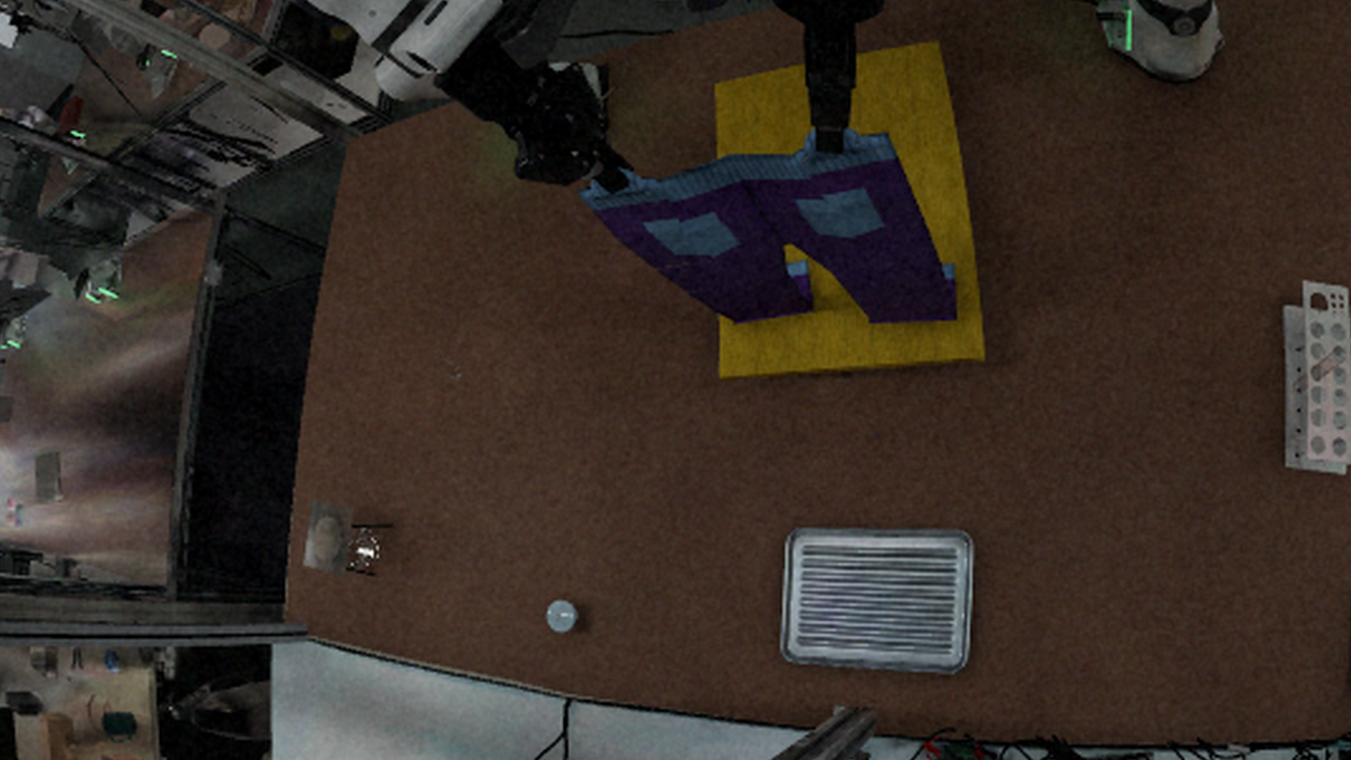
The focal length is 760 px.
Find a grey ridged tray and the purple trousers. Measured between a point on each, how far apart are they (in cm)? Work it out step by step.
Grey ridged tray: pixel (872, 571), depth ≈ 96.3 cm
Purple trousers: pixel (859, 220), depth ≈ 63.6 cm
Difference across the image ≈ 38.4 cm
Depth difference = 96.3 − 63.6 = 32.7 cm
Straight-line distance = √(difference across the image² + depth difference²) = √(38.4² + 32.7²) = 50.4 cm
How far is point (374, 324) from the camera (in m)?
1.517
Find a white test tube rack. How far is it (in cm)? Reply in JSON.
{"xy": [1321, 405], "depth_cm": 61.6}
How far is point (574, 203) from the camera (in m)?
1.300
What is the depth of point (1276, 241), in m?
0.720
